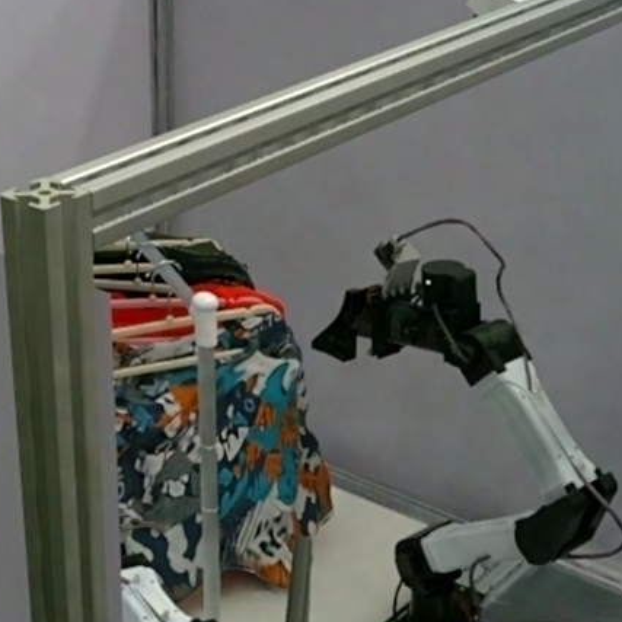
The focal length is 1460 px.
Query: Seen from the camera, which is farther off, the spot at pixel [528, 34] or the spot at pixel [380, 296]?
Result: The spot at pixel [380, 296]
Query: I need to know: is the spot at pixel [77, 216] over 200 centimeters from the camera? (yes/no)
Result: No
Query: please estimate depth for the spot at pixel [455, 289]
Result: 188 centimeters
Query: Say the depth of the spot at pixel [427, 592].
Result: 207 centimeters
